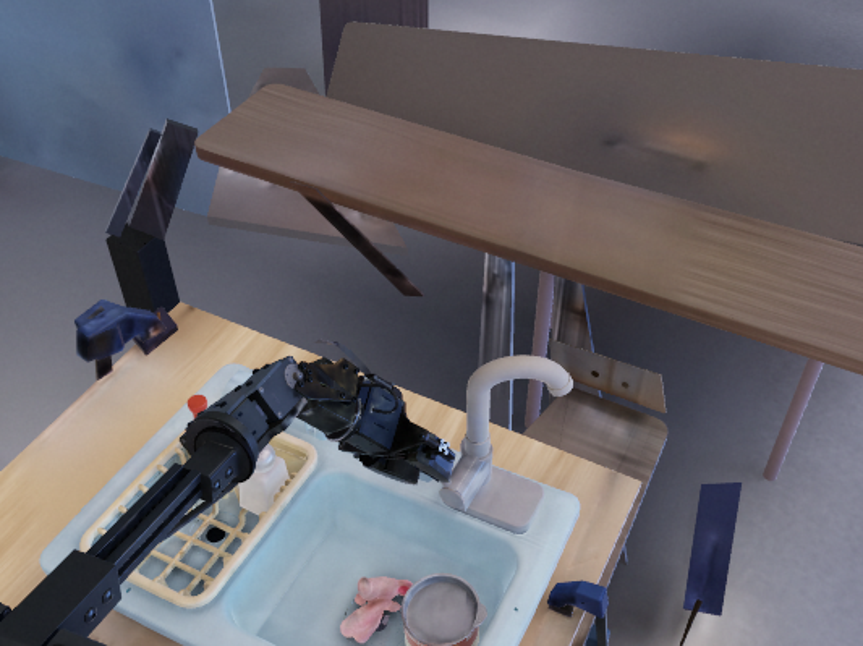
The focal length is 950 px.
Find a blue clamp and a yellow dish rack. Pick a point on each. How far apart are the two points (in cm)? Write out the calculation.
Blue clamp: pixel (99, 345), depth ≈ 101.4 cm
Yellow dish rack: pixel (300, 467), depth ≈ 88.1 cm
Difference across the image ≈ 26.9 cm
Depth difference = 101.4 - 88.1 = 13.3 cm
Distance = √(difference across the image² + depth difference²) = √(26.9² + 13.3²) = 30.0 cm
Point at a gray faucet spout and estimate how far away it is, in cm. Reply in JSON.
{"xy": [559, 382], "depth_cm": 77.9}
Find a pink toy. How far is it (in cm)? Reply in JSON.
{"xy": [378, 596], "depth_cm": 83.0}
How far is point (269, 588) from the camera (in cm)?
82.6
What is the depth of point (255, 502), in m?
0.859
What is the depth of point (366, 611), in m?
0.816
